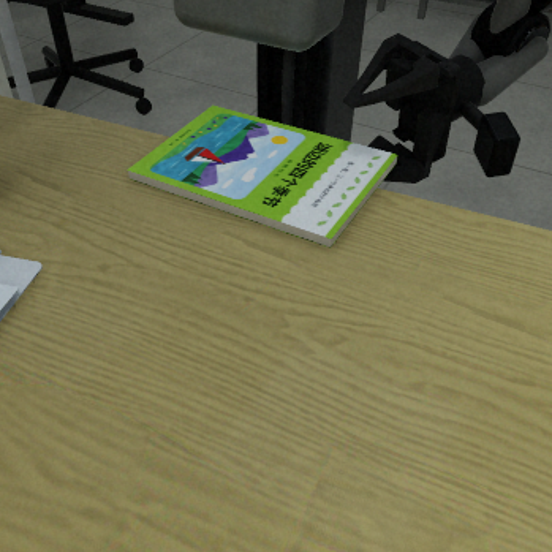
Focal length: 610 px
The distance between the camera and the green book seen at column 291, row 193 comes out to 556mm.
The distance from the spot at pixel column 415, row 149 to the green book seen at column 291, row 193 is 155mm.
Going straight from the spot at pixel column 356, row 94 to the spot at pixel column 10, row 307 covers 345mm.
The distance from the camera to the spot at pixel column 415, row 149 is 632mm.
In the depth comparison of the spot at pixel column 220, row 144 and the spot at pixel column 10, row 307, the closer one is the spot at pixel column 10, row 307.
